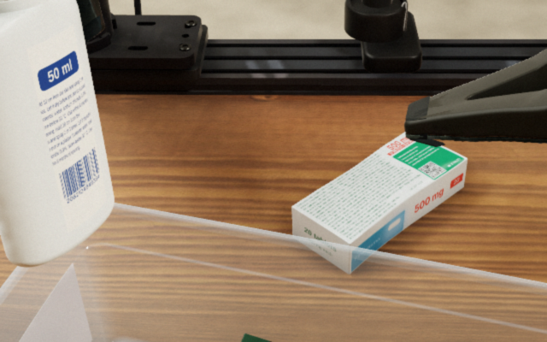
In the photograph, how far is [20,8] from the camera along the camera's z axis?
30.0 cm

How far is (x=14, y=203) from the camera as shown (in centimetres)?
31.7

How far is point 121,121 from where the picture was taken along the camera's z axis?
2.178 feet

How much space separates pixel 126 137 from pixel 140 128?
1.4cm

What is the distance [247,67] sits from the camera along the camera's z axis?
0.693 meters

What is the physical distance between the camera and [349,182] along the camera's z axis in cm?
55.6

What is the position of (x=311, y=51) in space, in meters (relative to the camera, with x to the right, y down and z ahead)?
(0.031, -0.098, 0.709)

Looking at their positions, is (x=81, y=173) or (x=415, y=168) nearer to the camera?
(x=81, y=173)

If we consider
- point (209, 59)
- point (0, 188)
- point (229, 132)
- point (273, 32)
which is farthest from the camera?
point (273, 32)

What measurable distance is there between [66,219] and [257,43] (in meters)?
0.415

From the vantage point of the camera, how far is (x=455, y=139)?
0.203m

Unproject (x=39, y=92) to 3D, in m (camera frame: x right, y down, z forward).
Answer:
(-0.084, -0.028, 0.310)

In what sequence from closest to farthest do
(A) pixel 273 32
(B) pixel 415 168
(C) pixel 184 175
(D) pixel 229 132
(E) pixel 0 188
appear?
(E) pixel 0 188 → (B) pixel 415 168 → (C) pixel 184 175 → (D) pixel 229 132 → (A) pixel 273 32

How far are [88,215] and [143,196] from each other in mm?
249

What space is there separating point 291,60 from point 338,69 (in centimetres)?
4.0

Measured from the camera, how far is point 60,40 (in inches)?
12.44

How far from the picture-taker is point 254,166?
616 millimetres

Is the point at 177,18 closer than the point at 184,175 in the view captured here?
No

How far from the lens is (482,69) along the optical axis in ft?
2.234

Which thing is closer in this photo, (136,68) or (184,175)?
(184,175)

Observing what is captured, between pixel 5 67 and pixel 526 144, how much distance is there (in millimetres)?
432

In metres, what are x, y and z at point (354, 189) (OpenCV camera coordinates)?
(0.052, 0.012, 0.550)

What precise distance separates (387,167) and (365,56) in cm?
14.0
